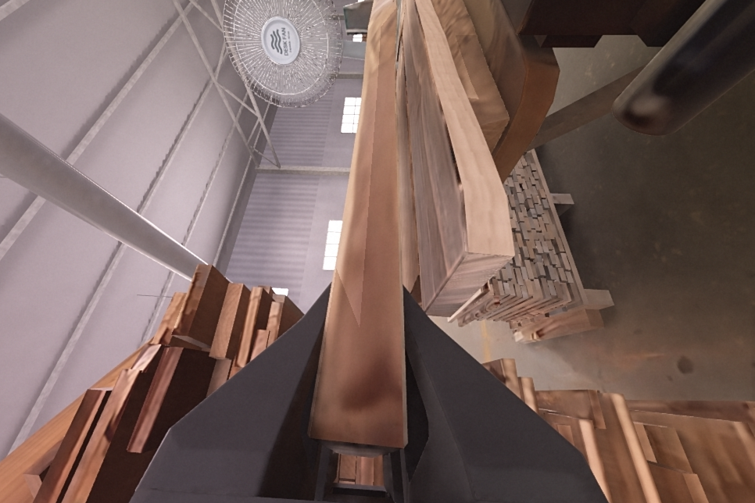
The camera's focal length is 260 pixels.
Find the distance between the dark metal rail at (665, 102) and the camera. Report lengths in cm. Reply in plain English. -> I'd say 10.9 centimeters.
quick check: the dark metal rail left or right of the tool tip
Reply in plain English. -> Easy: right.
